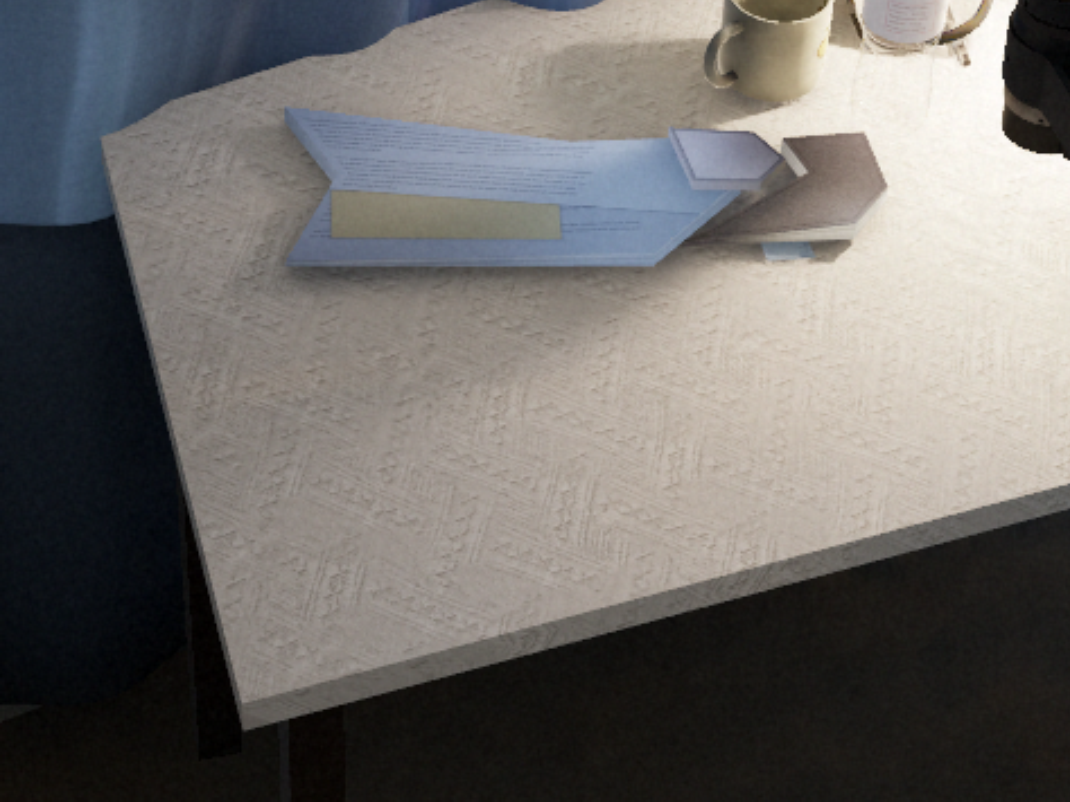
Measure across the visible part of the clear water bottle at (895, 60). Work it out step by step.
Physical size ≈ 5.7 cm
Edge pixels: (860, 55), (931, 65)
Size in pixels = √((931 − 860)² + (65 − 55)²) = 72 px
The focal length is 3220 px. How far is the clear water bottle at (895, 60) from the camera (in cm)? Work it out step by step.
Depth = focal length × physical size ÷ size in pixels = 3220 × 5.7 ÷ 72 = 254.9 cm
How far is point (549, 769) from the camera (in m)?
3.070
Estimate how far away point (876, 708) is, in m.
3.153
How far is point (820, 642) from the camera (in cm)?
320.4
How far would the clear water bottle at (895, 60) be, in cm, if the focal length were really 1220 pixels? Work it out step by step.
Depth = focal length × physical size ÷ size in pixels = 1220 × 5.7 ÷ 72 = 96.6 cm
